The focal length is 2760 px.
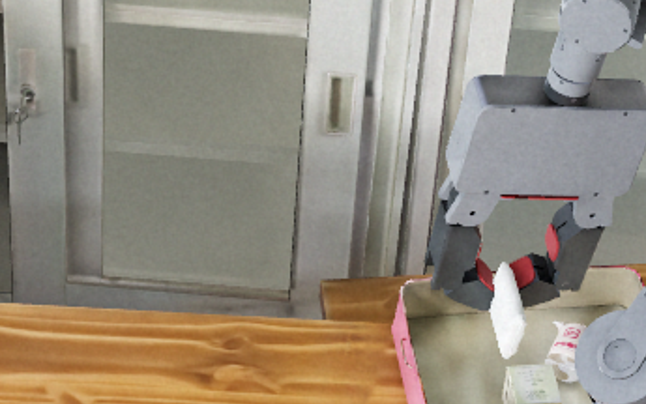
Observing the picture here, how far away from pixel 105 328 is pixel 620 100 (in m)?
0.57

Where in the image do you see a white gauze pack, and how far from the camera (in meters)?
[510, 318], 2.659 meters

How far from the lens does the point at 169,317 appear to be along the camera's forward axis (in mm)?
2766

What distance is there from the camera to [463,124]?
2.55 metres

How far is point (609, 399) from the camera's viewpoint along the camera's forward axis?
234.0 cm

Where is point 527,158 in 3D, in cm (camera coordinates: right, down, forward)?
(19.0, -4.1, 256.4)

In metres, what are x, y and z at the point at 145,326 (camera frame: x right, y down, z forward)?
(-0.177, 0.124, 2.755)

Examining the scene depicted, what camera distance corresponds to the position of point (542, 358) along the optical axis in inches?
108.41

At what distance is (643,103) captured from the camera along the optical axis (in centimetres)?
255.3

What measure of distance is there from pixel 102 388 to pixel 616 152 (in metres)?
0.55

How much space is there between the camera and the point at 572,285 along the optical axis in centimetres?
270.8

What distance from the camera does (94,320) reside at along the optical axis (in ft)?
9.04

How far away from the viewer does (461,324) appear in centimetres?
277.9

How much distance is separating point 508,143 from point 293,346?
348mm
